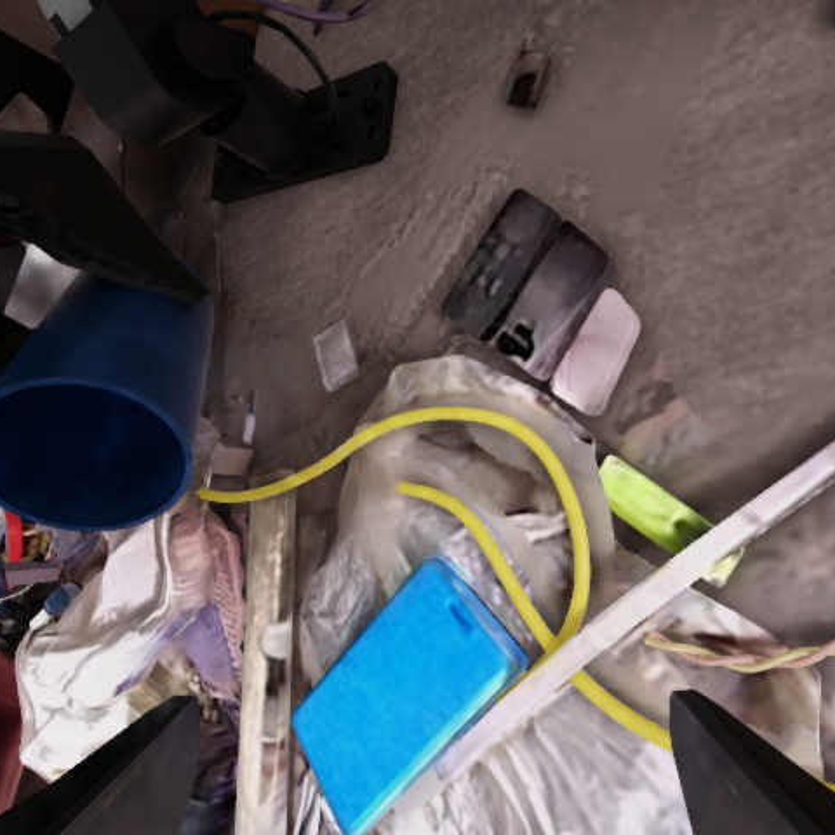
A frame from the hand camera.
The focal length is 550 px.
distance left right from fingers to the beige pole at <265, 529>? I need it in centimetres. Answer: From here, 12.1 cm to the left.
distance left right from fingers to the green lighter at <628, 487>? I need it in centimetres. Answer: From here, 8.6 cm to the right.
distance left right from fingers to the small pale pink block at <588, 378>? I need it in centimetres. Answer: From here, 7.0 cm to the right.
distance left right from fingers to the bright blue block at <428, 688>? I need it in centimetres. Answer: From here, 0.9 cm to the left.
distance left right from fingers to the long flat white strip at <512, 708>? I need it in centimetres. Answer: From here, 3.0 cm to the right.
distance left right from fingers to the dark rounded block at <503, 265>? I need it in centimetres. Answer: From here, 3.1 cm to the right.
